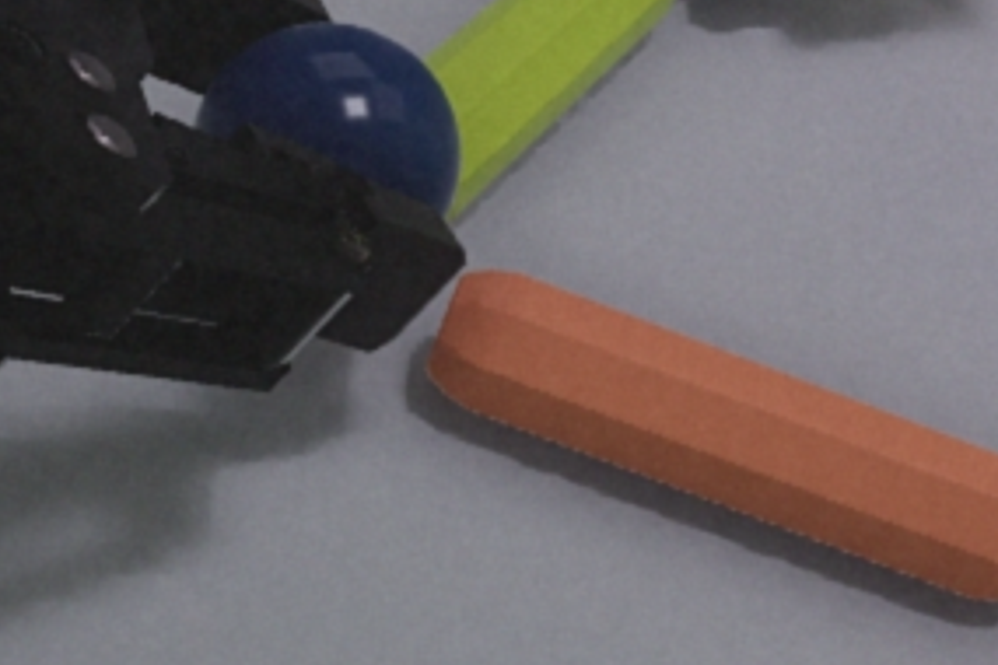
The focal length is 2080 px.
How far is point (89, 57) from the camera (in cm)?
19.3
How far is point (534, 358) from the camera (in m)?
0.265
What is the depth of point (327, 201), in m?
0.225
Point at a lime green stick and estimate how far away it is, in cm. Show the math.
Pixel: (548, 40)
Opposite edges: (490, 4), (579, 97)
Size in the image = √((579 − 490)² + (97 − 4)²) = 129 px
Real size ≈ 2.0 cm
Depth = focal length × real size / size in the image = 2080 × 2.0 / 129 = 32.2 cm
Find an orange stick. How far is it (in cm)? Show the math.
Pixel: (929, 484)
Opposite edges: (720, 503), (772, 368)
Size in the image = √((772 − 720)² + (503 − 368)²) = 145 px
Real size ≈ 1.9 cm
Depth = focal length × real size / size in the image = 2080 × 1.9 / 145 = 27.3 cm
